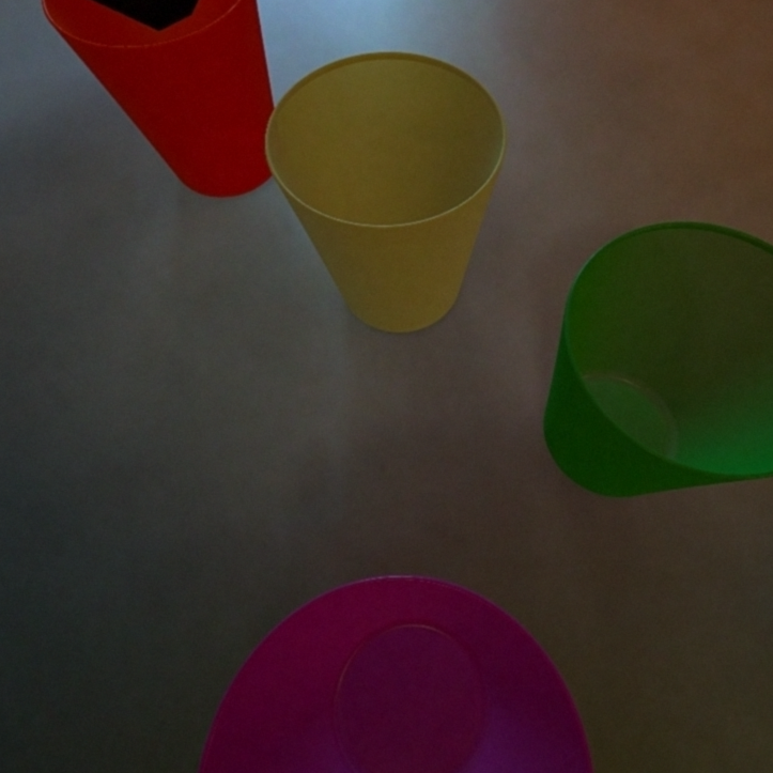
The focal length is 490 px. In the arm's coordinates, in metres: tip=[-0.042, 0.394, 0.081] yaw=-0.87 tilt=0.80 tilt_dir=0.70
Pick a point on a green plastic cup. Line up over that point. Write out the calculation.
Green plastic cup: at (636, 364)
Spot straight below the gripper: (413, 676)
Gap right in the picture ≈ 0.094 m
Gap up in the picture ≈ 0.119 m
Picture right, in the arm's axes = (cos(yaw), sin(yaw)) = (cos(-0.87), sin(-0.87)) = (0.645, -0.764)
Picture up, in the arm's axes = (-sin(yaw), cos(yaw)) = (0.764, 0.645)
Move = gap right · picture right + gap up · picture up = 0.094 · (0.645, -0.764) + 0.119 · (0.764, 0.645) = (0.152, 0.005) m
New position = tip + move = (-0.042, 0.394) + (0.152, 0.005) = (0.110, 0.399) m
Length of the move = √(0.152² + 0.005²) = 0.152 m
Lined up before the move (within 0.02 m)? 0.152 ≥ 0.02, so no
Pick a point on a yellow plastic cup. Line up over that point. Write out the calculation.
Yellow plastic cup: at (370, 133)
Spot straight below the gripper: (413, 676)
Gap right in the picture ≈ -0.018 m
Gap up in the picture ≈ 0.201 m
Picture right, in the arm's axes = (cos(yaw), sin(yaw)) = (cos(-0.87), sin(-0.87)) = (0.645, -0.764)
Picture up, in the arm's axes = (-sin(yaw), cos(yaw)) = (0.764, 0.645)
Move = gap right · picture right + gap up · picture up = -0.018 · (0.645, -0.764) + 0.201 · (0.764, 0.645) = (0.142, 0.143) m
New position = tip + move = (-0.042, 0.394) + (0.142, 0.143) = (0.100, 0.537) m
Length of the move = √(0.142² + 0.143²) = 0.202 m
Lined up before the move (within 0.02 m)? 0.202 ≥ 0.02, so no
